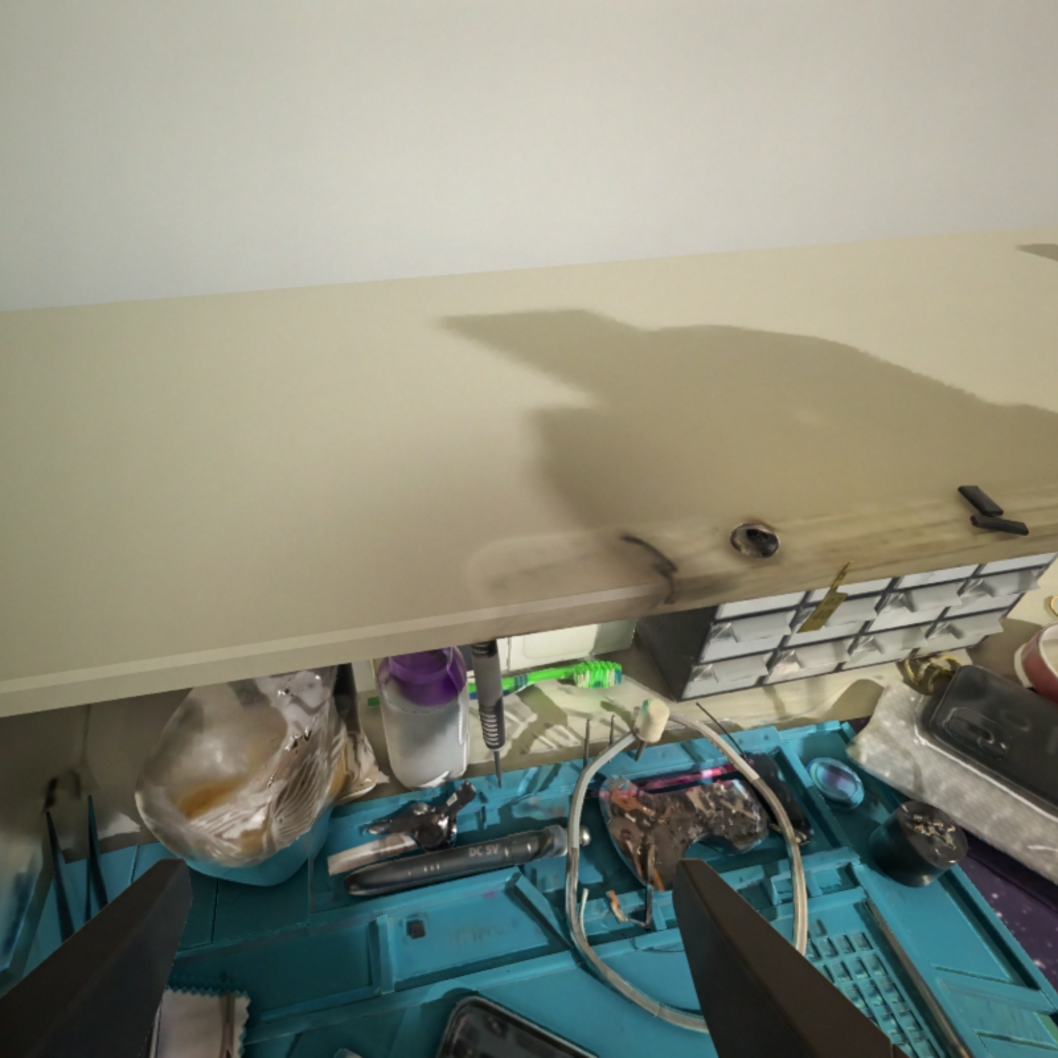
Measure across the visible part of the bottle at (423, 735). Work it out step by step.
Physical size: about 4.2 cm
Edge pixels: (386, 739), (469, 731)
Apparent size = sqrt((469 - 386)^2 + (739 - 731)^2) = 83 px
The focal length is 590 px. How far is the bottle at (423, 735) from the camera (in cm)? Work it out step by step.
Depth = focal length * physical size / apparent size = 590 * 4.2 / 83 = 29.9 cm
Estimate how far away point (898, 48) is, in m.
0.362
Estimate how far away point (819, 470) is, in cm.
20.0
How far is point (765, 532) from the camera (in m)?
0.171
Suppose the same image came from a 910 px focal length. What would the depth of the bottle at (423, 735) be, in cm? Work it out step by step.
Depth = focal length * physical size / apparent size = 910 * 4.2 / 83 = 46.0 cm
